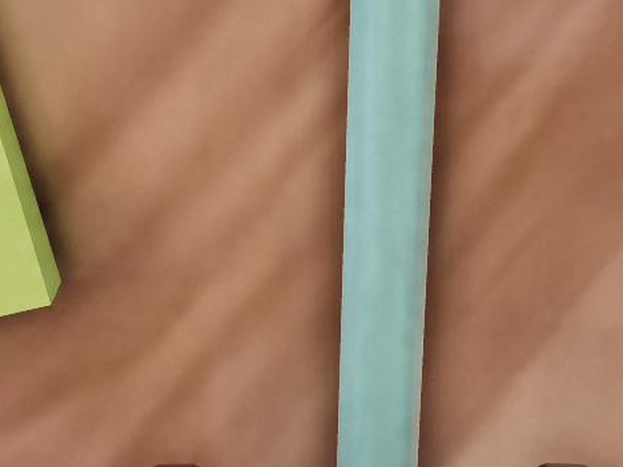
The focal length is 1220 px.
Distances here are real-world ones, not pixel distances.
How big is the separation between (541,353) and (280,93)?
0.035m

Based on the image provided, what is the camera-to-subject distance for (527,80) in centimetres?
10.8

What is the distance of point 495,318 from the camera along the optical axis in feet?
0.376

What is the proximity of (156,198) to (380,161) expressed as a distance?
0.070ft

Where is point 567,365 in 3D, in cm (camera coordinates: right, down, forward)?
(2.4, 1.2, 11.6)

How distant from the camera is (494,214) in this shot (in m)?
0.112

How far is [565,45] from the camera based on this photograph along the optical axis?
0.353 feet

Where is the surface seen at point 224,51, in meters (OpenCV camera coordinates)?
(-0.008, -0.016, 0.106)

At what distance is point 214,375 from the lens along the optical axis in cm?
11.5

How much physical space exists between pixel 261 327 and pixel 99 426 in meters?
0.018

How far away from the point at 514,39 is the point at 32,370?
0.175ft

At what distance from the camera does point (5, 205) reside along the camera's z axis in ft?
0.333

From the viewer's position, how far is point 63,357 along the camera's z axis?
0.373 ft

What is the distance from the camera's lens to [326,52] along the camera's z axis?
0.351 ft

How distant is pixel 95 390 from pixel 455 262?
0.117 ft

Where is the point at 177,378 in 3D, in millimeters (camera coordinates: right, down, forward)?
(-13, 14, 115)

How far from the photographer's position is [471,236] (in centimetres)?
11.2

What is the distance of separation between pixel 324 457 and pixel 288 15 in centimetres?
4.2
